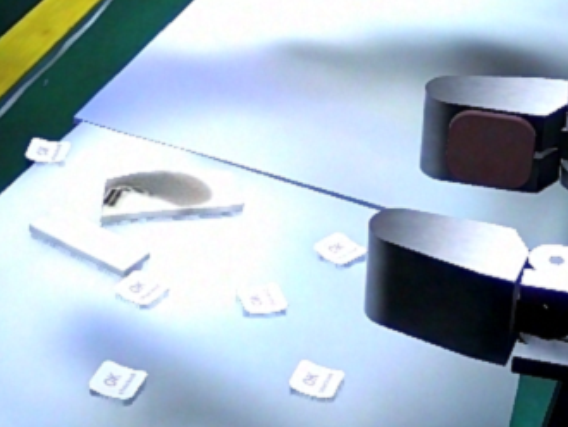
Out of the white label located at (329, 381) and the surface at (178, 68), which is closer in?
white label located at (329, 381)
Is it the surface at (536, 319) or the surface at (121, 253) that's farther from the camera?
surface at (121, 253)
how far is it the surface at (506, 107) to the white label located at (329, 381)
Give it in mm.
192
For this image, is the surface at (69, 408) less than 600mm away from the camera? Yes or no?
no
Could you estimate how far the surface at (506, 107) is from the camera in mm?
616
